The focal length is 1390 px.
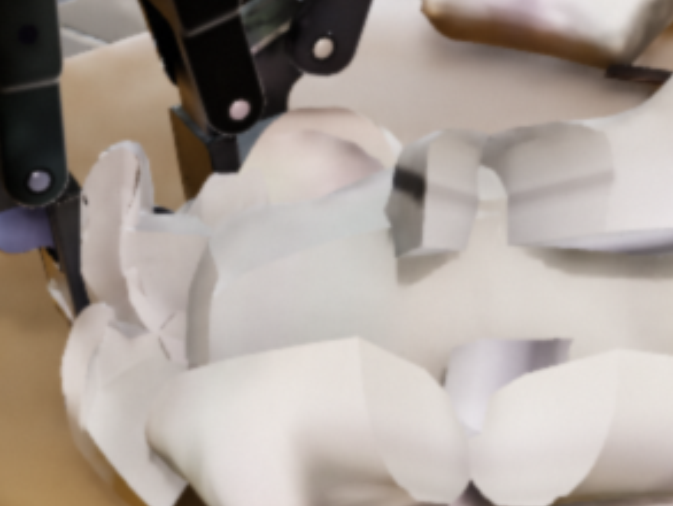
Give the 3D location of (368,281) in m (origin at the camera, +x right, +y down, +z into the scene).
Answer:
(0.005, 0.005, 0.232)

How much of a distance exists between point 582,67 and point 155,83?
142mm

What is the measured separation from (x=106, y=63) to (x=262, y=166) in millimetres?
239

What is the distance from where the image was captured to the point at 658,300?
23.3cm

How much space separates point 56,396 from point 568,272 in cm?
11.7

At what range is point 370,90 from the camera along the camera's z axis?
0.442 m

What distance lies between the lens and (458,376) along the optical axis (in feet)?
0.759

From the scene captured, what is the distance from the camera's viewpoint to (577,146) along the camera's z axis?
0.713 ft

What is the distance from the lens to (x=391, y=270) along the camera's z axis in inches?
9.10

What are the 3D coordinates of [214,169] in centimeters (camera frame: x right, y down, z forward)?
(-2.4, -1.6, 27.0)

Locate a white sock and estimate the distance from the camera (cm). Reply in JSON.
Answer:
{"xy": [614, 426], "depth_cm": 19.6}

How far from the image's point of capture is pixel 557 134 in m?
0.221

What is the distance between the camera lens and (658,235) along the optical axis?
0.216 m

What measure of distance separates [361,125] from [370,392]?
8.2cm

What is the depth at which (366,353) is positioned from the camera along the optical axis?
0.661 feet
